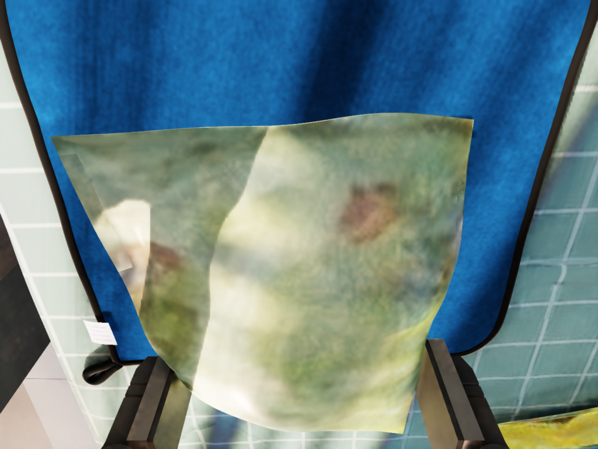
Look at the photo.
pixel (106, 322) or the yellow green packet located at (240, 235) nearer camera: The yellow green packet located at (240, 235)
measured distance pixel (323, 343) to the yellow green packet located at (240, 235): 3.4 centimeters
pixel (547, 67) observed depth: 22.0 centimeters
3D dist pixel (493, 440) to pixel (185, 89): 20.7 centimeters
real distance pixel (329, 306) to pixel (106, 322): 25.9 centimeters
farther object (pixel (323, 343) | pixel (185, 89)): Pixel (185, 89)
